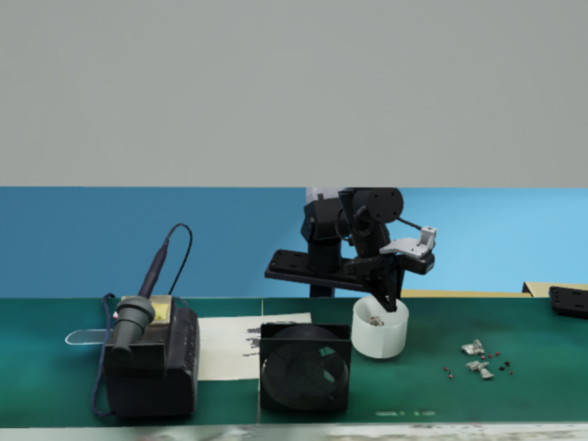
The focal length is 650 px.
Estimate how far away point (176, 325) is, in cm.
94.5
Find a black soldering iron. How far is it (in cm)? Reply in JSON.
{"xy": [144, 289], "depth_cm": 89.9}
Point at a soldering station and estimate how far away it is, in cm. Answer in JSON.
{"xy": [162, 401], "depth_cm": 88.8}
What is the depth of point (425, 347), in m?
1.049
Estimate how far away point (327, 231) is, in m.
1.142
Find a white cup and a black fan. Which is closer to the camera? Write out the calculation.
White cup: at (369, 335), depth ≈ 99.5 cm
Black fan: at (294, 375), depth ≈ 89.4 cm
Depths: 89.4 < 99.5
Answer: black fan
